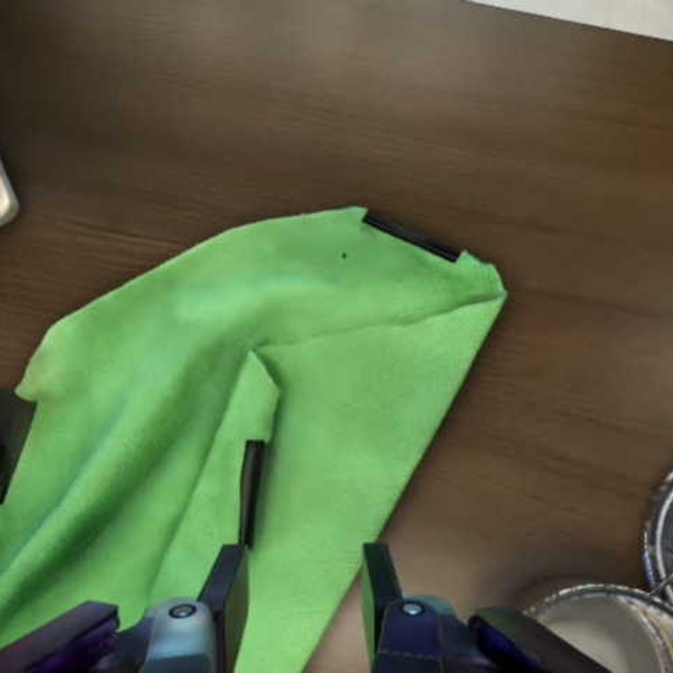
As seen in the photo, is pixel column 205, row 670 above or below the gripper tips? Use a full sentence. In the photo, pixel column 205, row 670 is below the gripper tips.
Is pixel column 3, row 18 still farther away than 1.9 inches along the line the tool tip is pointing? Yep
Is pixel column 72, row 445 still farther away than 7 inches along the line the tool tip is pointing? Nope
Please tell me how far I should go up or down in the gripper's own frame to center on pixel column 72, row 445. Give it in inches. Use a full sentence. The up/down move of the end effector in its own frame that lines it up with pixel column 72, row 445 is 0.9 inches up.
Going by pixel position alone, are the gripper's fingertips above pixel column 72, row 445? Nope.
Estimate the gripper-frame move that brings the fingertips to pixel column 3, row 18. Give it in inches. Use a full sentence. Using the gripper's own axes, the move from the fingertips to pixel column 3, row 18 is 6.4 inches left, 9.5 inches up and 4.5 inches forward.
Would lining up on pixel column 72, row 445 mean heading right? Nope
